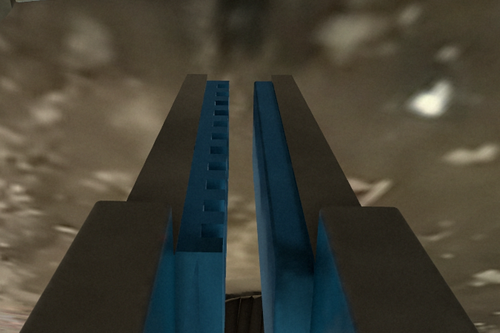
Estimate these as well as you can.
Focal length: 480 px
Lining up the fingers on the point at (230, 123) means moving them 0.002 m to the left and 0.014 m down.
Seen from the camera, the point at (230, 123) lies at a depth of 0.121 m.
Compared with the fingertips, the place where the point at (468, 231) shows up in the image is lower.
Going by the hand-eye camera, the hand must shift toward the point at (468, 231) down.
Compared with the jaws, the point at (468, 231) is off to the right.
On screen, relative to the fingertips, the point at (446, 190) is lower.
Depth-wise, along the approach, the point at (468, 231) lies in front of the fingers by 0.055 m.
